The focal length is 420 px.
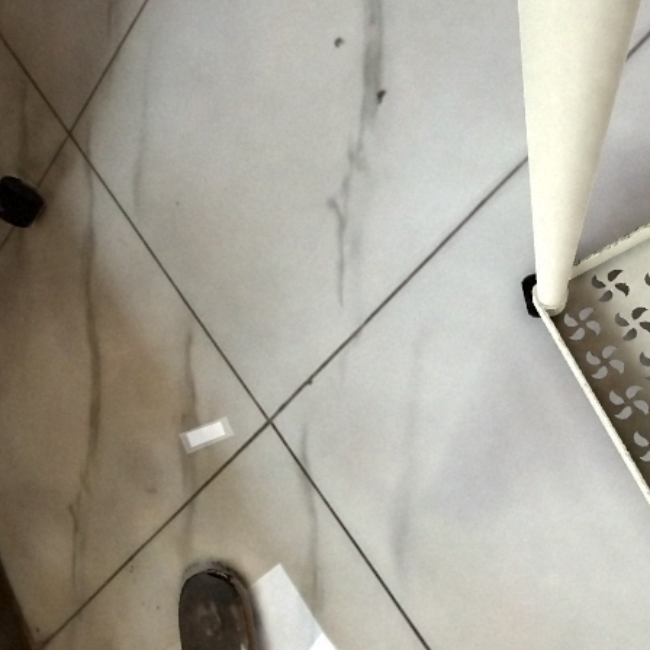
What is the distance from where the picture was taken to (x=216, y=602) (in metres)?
0.40

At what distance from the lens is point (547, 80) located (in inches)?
2.56

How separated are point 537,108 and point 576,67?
0.01 m

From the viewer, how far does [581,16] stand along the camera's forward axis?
53mm

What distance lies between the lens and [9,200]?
23.71 inches

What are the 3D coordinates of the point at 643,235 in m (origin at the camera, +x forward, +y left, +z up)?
(0.240, -0.192, 0.050)

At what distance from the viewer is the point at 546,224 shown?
121mm

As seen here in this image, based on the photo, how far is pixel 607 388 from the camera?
0.25 meters

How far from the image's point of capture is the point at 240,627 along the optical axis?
1.265 feet

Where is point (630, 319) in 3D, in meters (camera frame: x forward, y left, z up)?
(0.250, -0.195, 0.000)

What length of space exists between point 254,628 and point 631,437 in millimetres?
381

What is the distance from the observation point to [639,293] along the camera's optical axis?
0.820 feet

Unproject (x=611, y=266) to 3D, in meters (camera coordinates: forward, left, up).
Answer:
(0.260, -0.187, 0.034)

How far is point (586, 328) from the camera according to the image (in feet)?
0.86
